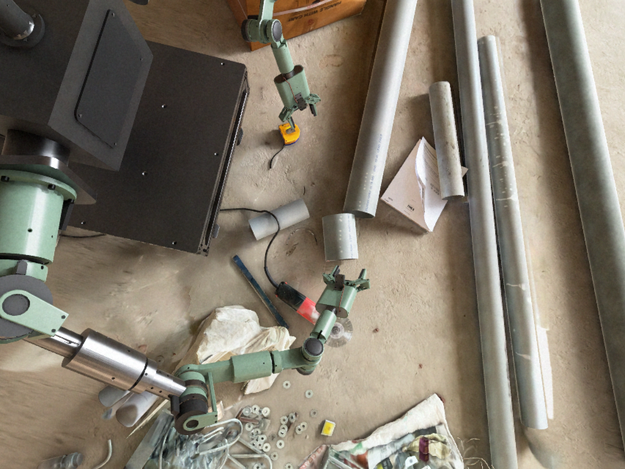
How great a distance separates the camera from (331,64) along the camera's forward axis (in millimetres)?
1346

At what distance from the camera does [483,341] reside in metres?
1.227

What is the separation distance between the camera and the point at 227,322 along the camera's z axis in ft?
3.388

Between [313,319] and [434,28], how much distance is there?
1255 millimetres

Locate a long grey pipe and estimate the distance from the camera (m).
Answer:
(502, 198), 1.276 m

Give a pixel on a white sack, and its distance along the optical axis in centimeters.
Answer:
[386, 437], 116.3 centimeters

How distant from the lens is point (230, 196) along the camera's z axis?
1.242 metres

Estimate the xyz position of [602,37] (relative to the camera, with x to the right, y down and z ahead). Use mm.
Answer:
(1223, -833, 1480)

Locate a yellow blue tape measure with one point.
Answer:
(286, 135)

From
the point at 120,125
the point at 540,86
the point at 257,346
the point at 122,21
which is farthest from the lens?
the point at 540,86

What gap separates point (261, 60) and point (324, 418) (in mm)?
1336

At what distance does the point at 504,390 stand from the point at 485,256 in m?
0.452

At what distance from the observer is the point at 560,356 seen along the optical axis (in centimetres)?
128.7

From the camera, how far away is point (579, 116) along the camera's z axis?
1315mm

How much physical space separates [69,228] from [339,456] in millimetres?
1214

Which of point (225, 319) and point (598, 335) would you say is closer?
point (225, 319)

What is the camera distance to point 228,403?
115.3cm

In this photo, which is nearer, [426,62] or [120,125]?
[120,125]

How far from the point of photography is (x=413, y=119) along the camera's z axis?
4.428ft

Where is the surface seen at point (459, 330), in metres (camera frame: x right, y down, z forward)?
(0.535, 0.349, 1.263)
